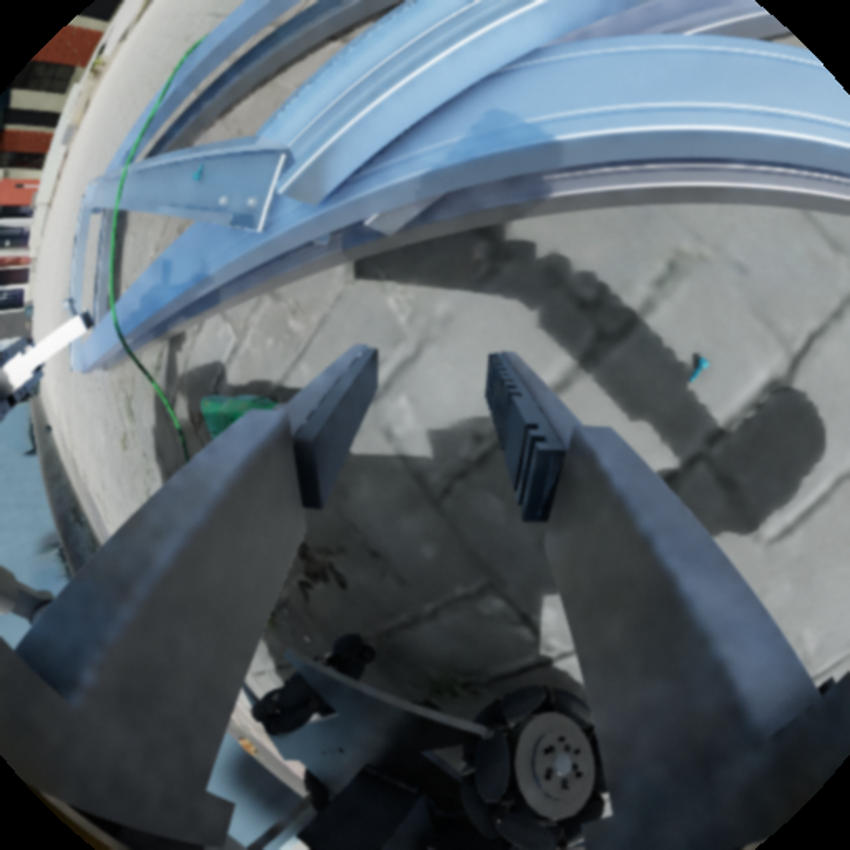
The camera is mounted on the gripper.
my fingertips and the surface at column 502, row 188, less than 0.1 metres apart?

nope

From fingertips to the surface at column 450, row 140, what's the distance? (Unit: m) Digits only.

0.160

Find: distance between gripper tips and the surface at column 414, row 721. (Unit: m) Digits only.

0.256

